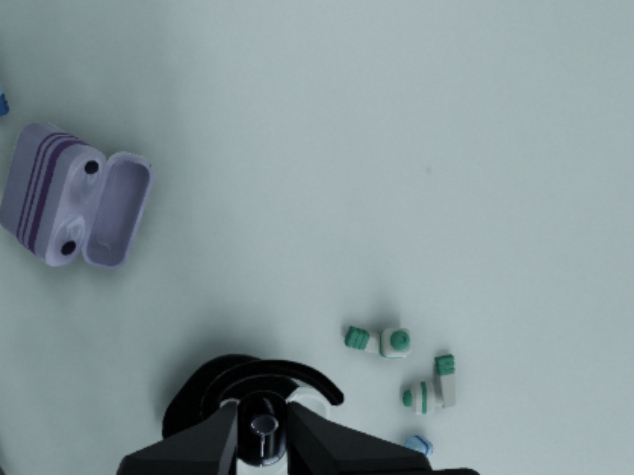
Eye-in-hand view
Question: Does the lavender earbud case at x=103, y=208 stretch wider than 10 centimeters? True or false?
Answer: False

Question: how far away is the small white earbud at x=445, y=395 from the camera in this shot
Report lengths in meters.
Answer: ~0.283 meters

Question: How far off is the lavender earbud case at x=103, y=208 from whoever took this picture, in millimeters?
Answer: ~239 millimeters

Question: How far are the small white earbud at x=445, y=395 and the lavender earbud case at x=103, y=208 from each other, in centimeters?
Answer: ~18.2 centimeters

